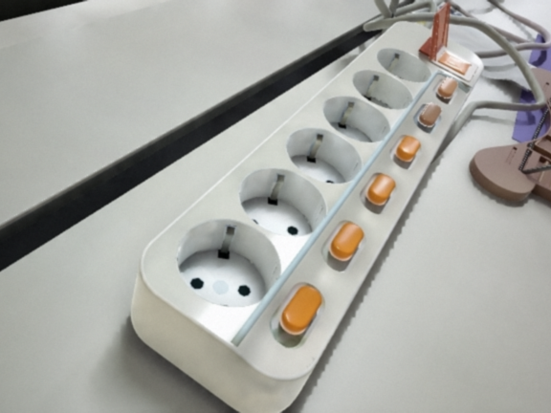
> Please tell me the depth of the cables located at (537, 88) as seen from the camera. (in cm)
42.9 cm
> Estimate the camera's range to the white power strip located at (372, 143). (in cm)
25.4 cm
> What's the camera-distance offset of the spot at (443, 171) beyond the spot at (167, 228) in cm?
15.3 cm
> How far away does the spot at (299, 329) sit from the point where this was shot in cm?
16.7 cm
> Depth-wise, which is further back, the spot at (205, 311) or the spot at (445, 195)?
The spot at (445, 195)
